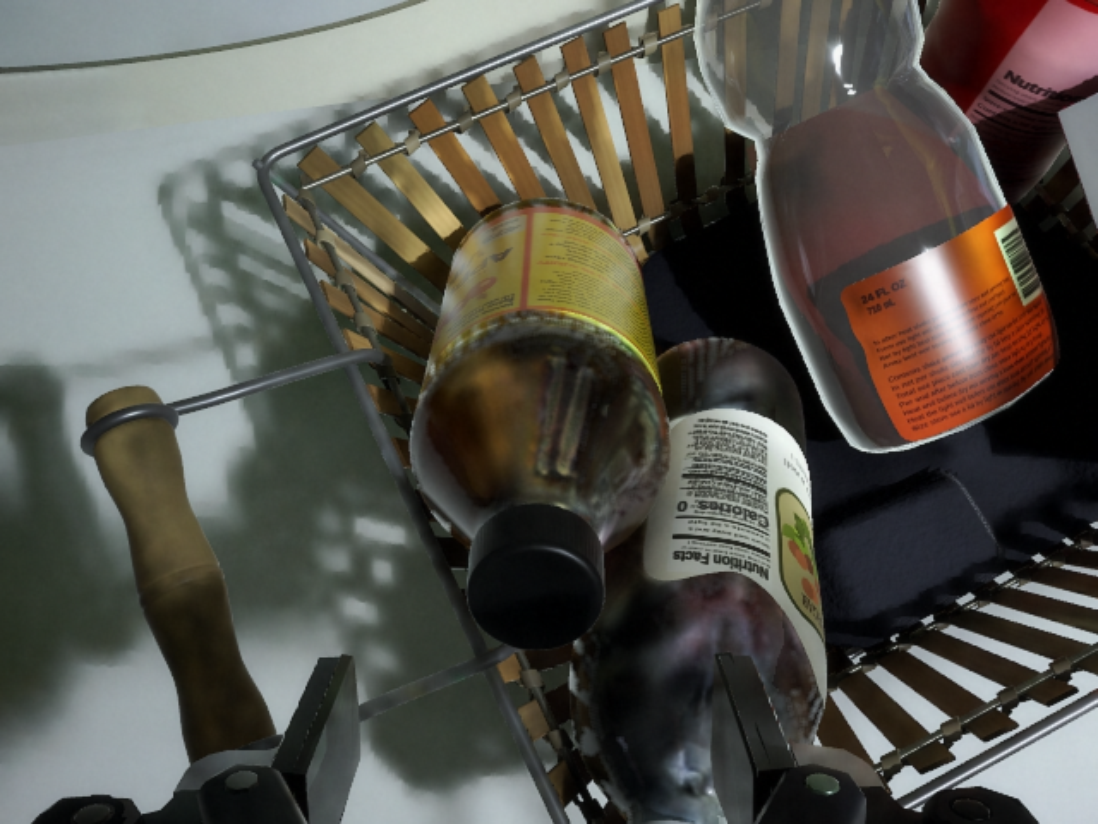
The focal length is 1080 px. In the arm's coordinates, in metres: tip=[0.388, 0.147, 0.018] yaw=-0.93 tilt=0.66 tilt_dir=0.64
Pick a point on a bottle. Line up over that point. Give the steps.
Bottle: at (587, 433)
Going straight down, the gripper lands at: (539, 737)
Gap right in the image ≈ 0.012 m
Gap up in the image ≈ 0.066 m
Image right, in the arm's axes = (cos(yaw), sin(yaw)) = (cos(-0.93), sin(-0.93)) = (0.598, -0.802)
Image up, in the arm's axes = (-sin(yaw), cos(yaw)) = (0.802, 0.598)
Move = gap right × image right + gap up × image up = 0.012 × (0.598, -0.802) + 0.066 × (0.802, 0.598) = (0.060, 0.030) m
New position = tip + move = (0.388, 0.147) + (0.060, 0.030) = (0.448, 0.177) m
Distance to move = √(0.060² + 0.030²) = 0.067 m
Lined up already (within 0.02 m)? 0.067 ≥ 0.02, so no
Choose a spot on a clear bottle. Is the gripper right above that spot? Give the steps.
Clear bottle: at (856, 148)
Going straight down, the gripper lands at: (539, 737)
Gap right in the image ≈ 0.098 m
Gap up in the image ≈ 0.174 m
Image right, in the arm's axes = (cos(yaw), sin(yaw)) = (cos(-0.93), sin(-0.93)) = (0.598, -0.802)
Image up, in the arm's axes = (-sin(yaw), cos(yaw)) = (0.802, 0.598)
Move = gap right × image right + gap up × image up = 0.098 × (0.598, -0.802) + 0.174 × (0.802, 0.598) = (0.198, 0.025) m
New position = tip + move = (0.388, 0.147) + (0.198, 0.025) = (0.586, 0.172) m
Distance to move = √(0.198² + 0.025²) = 0.200 m
Lined up (within 0.02 m)? 0.200 ≥ 0.02, so no
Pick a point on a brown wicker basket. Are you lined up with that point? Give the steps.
Brown wicker basket: at (114, 438)
Going straight down, the gripper lands at: (539, 737)
Gap right in the image ≈ -0.102 m
Gap up in the image ≈ 0.065 m
Image right, in the arm's axes = (cos(yaw), sin(yaw)) = (cos(-0.93), sin(-0.93)) = (0.598, -0.802)
Image up, in the arm's axes = (-sin(yaw), cos(yaw)) = (0.802, 0.598)
Move = gap right × image right + gap up × image up = -0.102 × (0.598, -0.802) + 0.065 × (0.802, 0.598) = (-0.009, 0.121) m
New position = tip + move = (0.388, 0.147) + (-0.009, 0.121) = (0.379, 0.268) m
Distance to move = √((-0.009)² + 0.121²) = 0.121 m
Lined up (within 0.02 m)? 0.121 ≥ 0.02, so no
